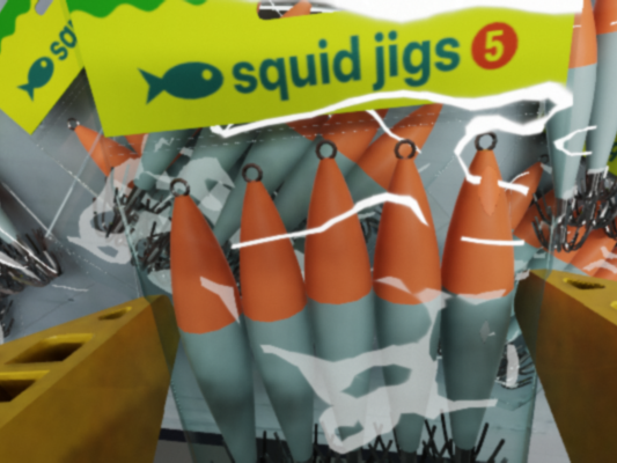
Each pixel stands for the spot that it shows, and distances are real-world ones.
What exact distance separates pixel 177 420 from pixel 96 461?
20.3 centimetres

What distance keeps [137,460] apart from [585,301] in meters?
0.10

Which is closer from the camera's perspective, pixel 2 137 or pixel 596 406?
pixel 596 406

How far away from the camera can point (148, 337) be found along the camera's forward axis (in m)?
0.09

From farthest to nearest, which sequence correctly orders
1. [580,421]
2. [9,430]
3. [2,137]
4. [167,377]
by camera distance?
[2,137] > [167,377] > [580,421] > [9,430]

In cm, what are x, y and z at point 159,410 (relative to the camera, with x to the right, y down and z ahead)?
(-3.6, 4.3, 9.2)

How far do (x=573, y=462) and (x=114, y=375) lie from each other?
96 millimetres

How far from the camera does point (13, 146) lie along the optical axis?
0.607ft

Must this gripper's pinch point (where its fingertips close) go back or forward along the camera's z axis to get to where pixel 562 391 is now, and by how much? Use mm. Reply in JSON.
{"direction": "back", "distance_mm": 19}

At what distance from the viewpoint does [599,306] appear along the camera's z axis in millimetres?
68

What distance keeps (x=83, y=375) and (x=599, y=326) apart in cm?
9.2

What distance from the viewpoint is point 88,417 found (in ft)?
0.23

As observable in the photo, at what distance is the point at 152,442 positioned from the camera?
0.09 meters

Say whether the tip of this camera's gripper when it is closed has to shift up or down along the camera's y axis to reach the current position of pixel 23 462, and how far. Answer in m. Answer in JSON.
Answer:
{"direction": "down", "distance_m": 0.016}

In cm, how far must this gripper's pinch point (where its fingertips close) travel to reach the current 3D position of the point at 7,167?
18.8

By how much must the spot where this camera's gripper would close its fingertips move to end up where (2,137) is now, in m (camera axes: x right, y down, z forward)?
(-0.155, -0.063, 0.085)

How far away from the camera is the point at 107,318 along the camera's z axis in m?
0.09

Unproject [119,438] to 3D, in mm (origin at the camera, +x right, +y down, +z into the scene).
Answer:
(-38, 42, 77)

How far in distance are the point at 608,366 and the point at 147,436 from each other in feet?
0.31

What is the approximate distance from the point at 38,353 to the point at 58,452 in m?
0.02

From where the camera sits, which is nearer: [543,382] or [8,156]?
[543,382]

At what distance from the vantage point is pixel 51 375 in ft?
0.21

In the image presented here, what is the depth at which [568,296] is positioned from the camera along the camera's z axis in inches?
2.90

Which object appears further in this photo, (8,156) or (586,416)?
(8,156)

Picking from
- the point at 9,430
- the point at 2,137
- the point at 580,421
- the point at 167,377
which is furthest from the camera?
the point at 2,137

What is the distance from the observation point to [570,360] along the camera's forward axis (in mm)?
75

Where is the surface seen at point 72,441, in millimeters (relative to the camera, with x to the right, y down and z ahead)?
(-40, 36, 65)
